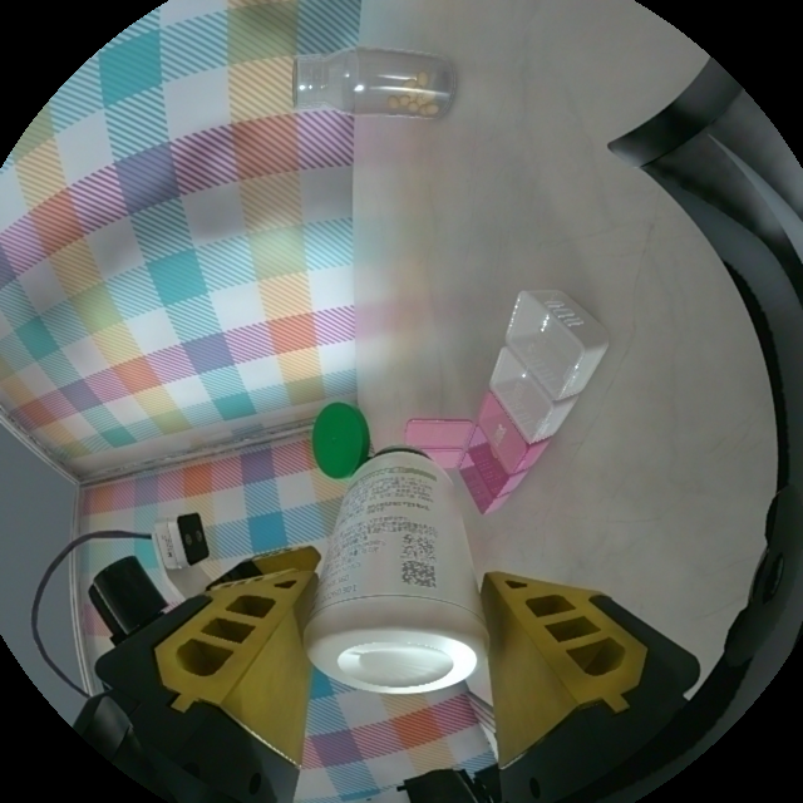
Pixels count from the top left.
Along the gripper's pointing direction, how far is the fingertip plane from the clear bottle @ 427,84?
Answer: 95 millimeters.
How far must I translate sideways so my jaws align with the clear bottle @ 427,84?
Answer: 16 millimeters to the right.
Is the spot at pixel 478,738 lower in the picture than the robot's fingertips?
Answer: Yes.
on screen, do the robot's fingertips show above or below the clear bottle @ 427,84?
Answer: Below.
